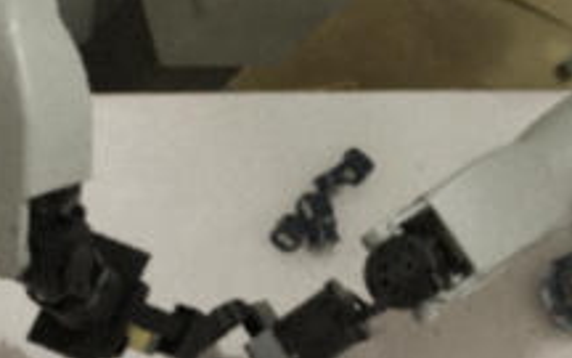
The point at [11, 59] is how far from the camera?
1.46 meters
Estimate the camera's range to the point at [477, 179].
1.78 meters
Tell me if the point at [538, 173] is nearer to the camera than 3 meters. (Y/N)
Y
